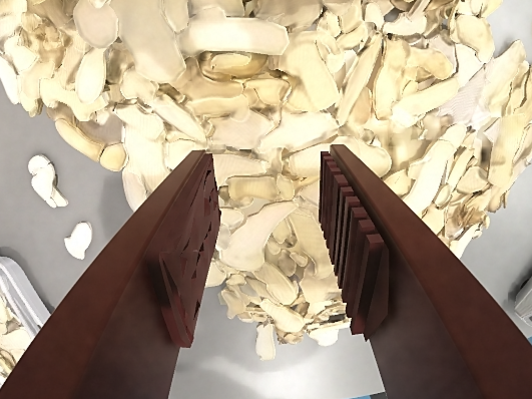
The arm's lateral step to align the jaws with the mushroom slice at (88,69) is 3 inches left.
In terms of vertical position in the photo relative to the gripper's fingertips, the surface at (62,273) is further down.
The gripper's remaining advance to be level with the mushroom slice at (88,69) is 2 inches.
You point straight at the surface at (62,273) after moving 7 inches left and 5 inches down.
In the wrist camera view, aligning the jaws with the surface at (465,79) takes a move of 5 inches right and 1 inch up.
